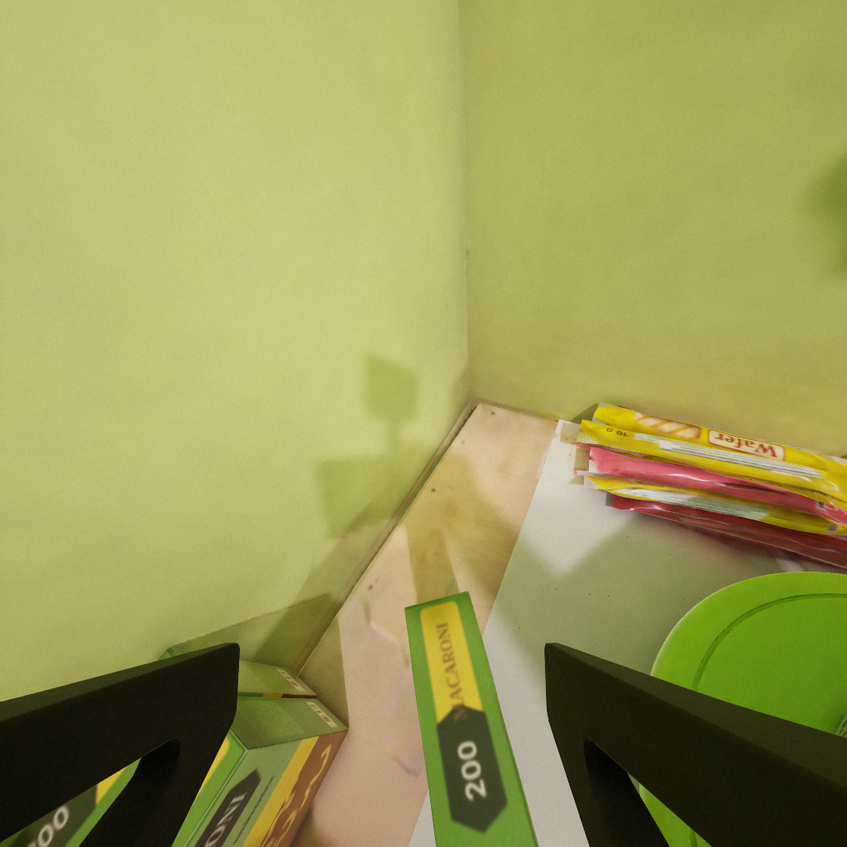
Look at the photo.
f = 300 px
Query: how far away is the pink wrapped wafer seen at (838,554) from the camera in this shot
(Unit: mm) Digits only.
Result: 258
Query: how far away is the yellow wrapped wafer seen at (705,502) from the camera in this shot
(Unit: mm) Digits only.
Result: 293
Query: how far away is the spot at pixel (408,624) from the camera in this shot
(Unit: mm) Digits only.
Result: 158
